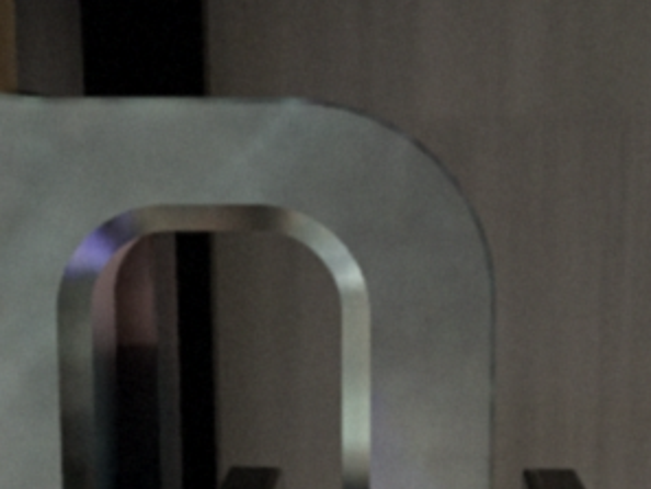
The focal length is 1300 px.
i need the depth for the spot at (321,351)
91.6 cm

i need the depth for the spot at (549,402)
91.4 cm

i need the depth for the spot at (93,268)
15.1 cm

